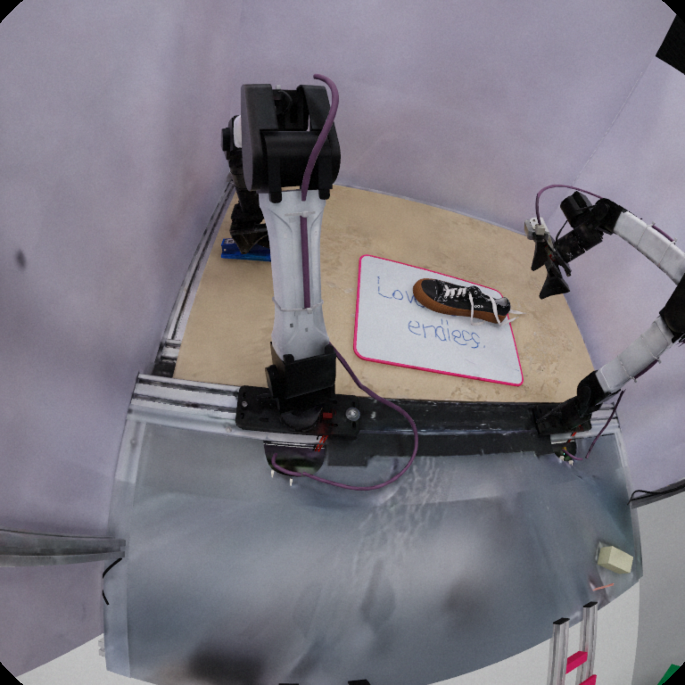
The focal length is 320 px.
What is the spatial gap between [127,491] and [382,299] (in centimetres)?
62.2

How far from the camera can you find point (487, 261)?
904mm

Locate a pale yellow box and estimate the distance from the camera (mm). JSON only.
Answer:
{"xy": [610, 557], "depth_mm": 427}

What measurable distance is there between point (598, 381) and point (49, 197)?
0.889m

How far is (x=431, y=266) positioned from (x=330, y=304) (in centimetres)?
32.4

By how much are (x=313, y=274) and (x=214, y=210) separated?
2.219ft

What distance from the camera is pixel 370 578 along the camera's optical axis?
0.402 meters

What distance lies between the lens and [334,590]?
0.382 meters

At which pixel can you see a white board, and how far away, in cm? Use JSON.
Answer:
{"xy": [408, 344], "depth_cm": 65.6}

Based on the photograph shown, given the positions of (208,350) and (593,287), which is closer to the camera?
(208,350)

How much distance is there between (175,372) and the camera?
0.519 meters

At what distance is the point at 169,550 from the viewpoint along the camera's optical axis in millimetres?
359

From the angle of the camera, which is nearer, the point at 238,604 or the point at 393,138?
the point at 238,604

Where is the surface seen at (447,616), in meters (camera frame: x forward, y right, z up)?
(0.377, 0.173, -0.453)

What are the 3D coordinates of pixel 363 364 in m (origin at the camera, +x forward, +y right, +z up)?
(0.615, 0.040, -0.042)

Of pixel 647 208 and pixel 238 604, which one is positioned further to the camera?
pixel 647 208

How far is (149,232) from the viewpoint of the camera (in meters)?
0.459

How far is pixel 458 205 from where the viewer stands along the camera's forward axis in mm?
1046

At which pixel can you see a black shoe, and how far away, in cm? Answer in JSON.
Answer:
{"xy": [459, 302], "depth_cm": 71.3}

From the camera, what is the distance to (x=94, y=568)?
0.283 m
